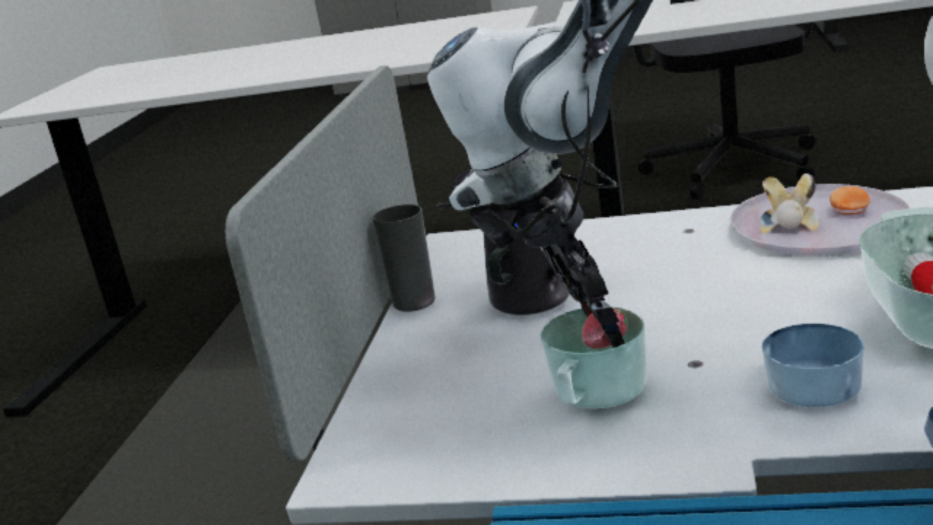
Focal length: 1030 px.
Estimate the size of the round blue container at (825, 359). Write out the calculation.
Physical size ≈ 10.5 cm
Opposite edges: (763, 366), (862, 366)
Apparent size = 862 - 763 = 99 px
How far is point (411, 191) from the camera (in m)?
1.83
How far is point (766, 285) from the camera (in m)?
1.46
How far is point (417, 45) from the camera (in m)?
2.87
